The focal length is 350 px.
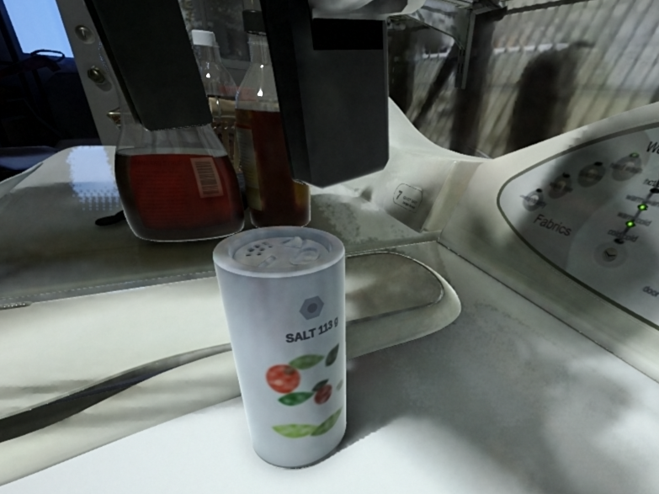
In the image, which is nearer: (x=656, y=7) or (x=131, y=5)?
(x=131, y=5)

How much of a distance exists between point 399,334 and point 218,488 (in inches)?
4.74

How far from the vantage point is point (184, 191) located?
35.9 cm

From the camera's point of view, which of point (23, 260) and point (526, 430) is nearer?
point (526, 430)

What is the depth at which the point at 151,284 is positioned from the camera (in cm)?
29.0

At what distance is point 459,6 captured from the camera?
761mm

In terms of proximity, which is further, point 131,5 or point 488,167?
point 488,167

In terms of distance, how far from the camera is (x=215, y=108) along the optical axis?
0.476m

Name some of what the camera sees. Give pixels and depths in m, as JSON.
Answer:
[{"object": "salt shaker", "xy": [263, 265], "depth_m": 0.113}, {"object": "detergent dispenser lid", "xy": [126, 335], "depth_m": 0.205}]

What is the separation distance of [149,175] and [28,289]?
12.0cm

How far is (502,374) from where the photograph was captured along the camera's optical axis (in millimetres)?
174

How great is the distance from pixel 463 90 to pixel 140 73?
81.9cm

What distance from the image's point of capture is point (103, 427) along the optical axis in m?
0.161

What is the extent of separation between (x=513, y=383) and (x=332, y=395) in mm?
109

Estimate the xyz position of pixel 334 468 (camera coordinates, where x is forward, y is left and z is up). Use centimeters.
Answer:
(13.4, -0.4, -9.2)

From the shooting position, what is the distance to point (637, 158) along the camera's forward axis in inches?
8.13

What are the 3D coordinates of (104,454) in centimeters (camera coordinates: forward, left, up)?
(15.3, 8.6, -8.6)

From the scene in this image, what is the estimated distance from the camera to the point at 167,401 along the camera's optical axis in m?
0.172
